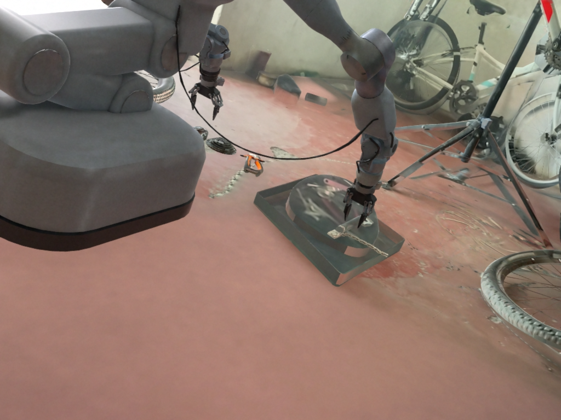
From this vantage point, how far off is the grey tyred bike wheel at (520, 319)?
1.90 metres
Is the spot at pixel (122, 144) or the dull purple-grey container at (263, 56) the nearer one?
the spot at pixel (122, 144)
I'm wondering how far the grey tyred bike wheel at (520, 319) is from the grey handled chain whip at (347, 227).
0.56 metres
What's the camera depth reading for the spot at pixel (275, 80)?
3.48 metres
